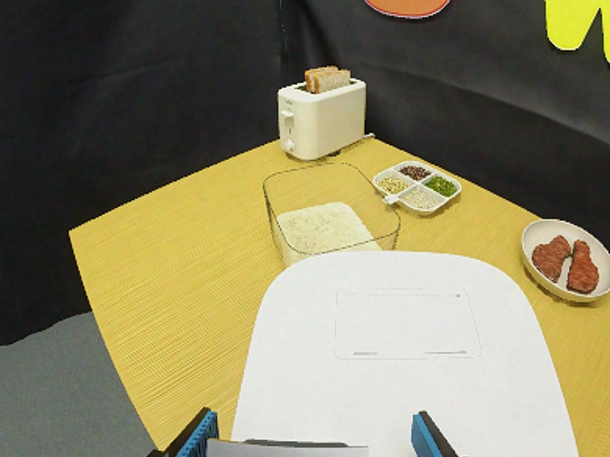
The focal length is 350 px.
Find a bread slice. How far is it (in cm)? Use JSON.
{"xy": [327, 83], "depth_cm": 80.9}
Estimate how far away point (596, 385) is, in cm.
36.0
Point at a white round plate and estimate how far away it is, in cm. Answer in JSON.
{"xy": [601, 262], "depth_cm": 54.1}
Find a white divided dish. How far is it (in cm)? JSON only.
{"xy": [415, 187], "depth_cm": 73.2}
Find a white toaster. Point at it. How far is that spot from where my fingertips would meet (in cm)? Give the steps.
Where the fingertips would meet: at (313, 431), depth ~ 14.0 cm
White toaster: at (321, 116), depth ~ 78.4 cm
Forward = object depth - fingertip depth = 78.4 - 14.0 = 64.4 cm
Right of the fingertips ~ -0.9 cm
Down from the fingertips ~ -31.2 cm
Distance = sqrt(forward**2 + right**2 + down**2) = sqrt(64.4**2 + (-0.9)**2 + (-31.2)**2) = 71.6 cm
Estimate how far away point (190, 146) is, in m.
1.184
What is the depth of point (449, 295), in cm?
27.8
